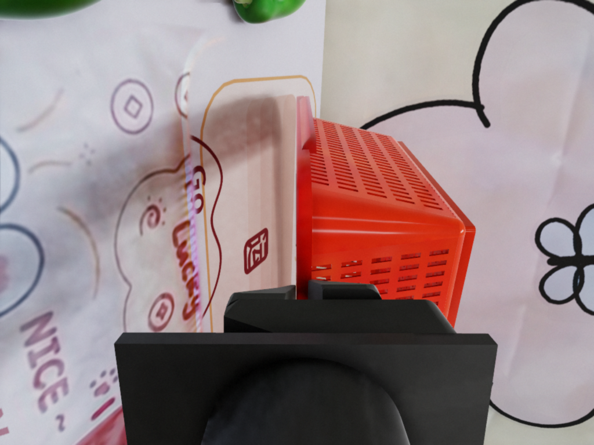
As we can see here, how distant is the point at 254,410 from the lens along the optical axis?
0.305 ft

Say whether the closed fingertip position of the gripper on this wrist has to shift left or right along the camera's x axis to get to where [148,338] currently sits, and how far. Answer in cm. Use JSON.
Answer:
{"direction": "left", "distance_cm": 4.3}

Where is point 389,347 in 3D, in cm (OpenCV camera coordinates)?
(2.5, 3.3, 10.8)

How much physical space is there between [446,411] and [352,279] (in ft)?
0.363

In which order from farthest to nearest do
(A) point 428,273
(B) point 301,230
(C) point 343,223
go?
(A) point 428,273, (C) point 343,223, (B) point 301,230

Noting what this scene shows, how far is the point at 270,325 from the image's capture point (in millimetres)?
124

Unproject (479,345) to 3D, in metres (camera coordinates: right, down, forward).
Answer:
(0.048, 0.033, 0.108)

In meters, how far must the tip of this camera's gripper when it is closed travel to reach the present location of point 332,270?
0.020

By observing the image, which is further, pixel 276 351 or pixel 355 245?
pixel 355 245

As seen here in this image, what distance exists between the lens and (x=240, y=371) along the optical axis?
0.361ft

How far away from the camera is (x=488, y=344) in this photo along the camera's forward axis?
0.108 metres

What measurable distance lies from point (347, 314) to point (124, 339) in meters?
0.065

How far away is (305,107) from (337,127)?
68 millimetres

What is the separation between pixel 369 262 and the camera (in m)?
0.218

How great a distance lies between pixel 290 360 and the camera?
0.108m

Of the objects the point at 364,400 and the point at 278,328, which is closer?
the point at 364,400

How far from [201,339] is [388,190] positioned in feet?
0.537

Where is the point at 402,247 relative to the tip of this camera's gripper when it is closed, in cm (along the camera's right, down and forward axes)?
(5.5, -2.4, 0.4)

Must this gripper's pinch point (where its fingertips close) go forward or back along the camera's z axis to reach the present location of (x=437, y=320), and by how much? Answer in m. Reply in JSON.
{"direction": "back", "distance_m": 0.095}

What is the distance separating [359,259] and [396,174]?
0.292 ft

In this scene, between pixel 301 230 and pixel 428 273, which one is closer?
pixel 301 230

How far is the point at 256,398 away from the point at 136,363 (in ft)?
0.119

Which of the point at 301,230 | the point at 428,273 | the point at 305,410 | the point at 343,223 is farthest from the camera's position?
the point at 428,273

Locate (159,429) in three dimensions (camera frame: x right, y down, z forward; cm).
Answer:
(-3.9, 5.9, 11.5)

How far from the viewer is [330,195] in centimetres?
21.5

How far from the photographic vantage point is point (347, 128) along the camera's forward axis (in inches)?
14.59

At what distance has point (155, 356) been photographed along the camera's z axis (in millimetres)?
109
